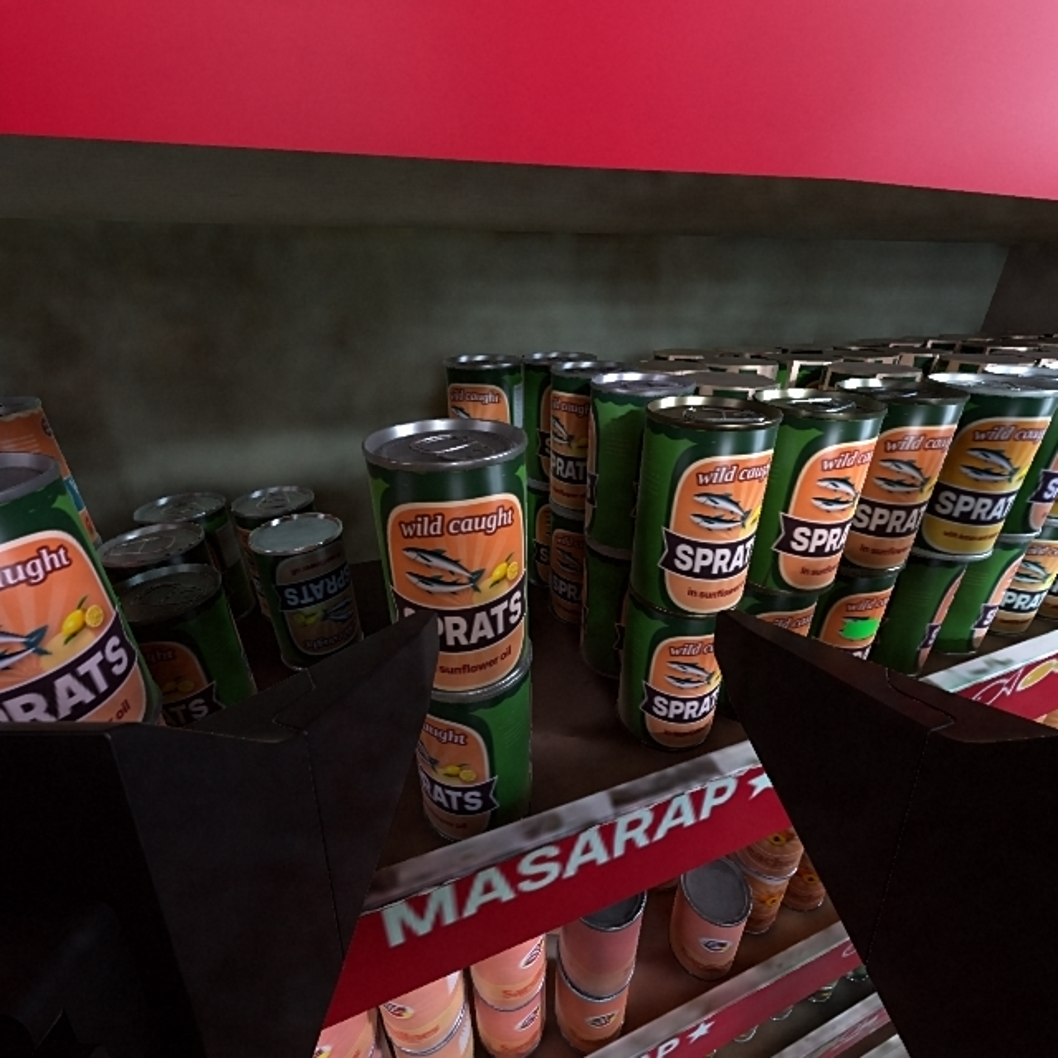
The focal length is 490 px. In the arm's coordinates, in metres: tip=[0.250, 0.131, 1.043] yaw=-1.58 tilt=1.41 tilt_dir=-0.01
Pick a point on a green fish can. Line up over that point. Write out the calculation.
Green fish can: pixel (440, 486)
Going straight down, the gripper lands: below the picture
Gap right in the picture ≈ -0.036 m
Gap up in the picture ≈ 0.045 m
Picture right, in the arm's axes = (cos(yaw), sin(yaw)) = (cos(-1.58), sin(-1.58)) = (-0.009, -1.000)
Picture up, in the arm's axes = (-sin(yaw), cos(yaw)) = (1.000, -0.009)
Move = gap right × picture right + gap up × picture up = -0.036 × (-0.009, -1.000) + 0.045 × (1.000, -0.009) = (0.045, 0.036) m
New position = tip + move = (0.250, 0.131) + (0.045, 0.036) = (0.295, 0.167) m
Distance to move = √(0.045² + 0.036²) = 0.058 m
Already lined up (within 0.02 m)? 0.058 ≥ 0.02, so no
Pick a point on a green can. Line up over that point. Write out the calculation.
Green can: pixel (680, 475)
Going straight down, the gripper lands: below the picture
Gap right in the picture ≈ 0.048 m
Gap up in the picture ≈ 0.096 m
Picture right, in the arm's axes = (cos(yaw), sin(yaw)) = (cos(-1.58), sin(-1.58)) = (-0.009, -1.000)
Picture up, in the arm's axes = (-sin(yaw), cos(yaw)) = (1.000, -0.009)
Move = gap right × picture right + gap up × picture up = 0.048 × (-0.009, -1.000) + 0.096 × (1.000, -0.009) = (0.096, -0.049) m
New position = tip + move = (0.250, 0.131) + (0.096, -0.049) = (0.346, 0.082) m
Distance to move = √(0.096² + (-0.049)²) = 0.108 m
Already lined up (within 0.02 m)? 0.108 ≥ 0.02, so no
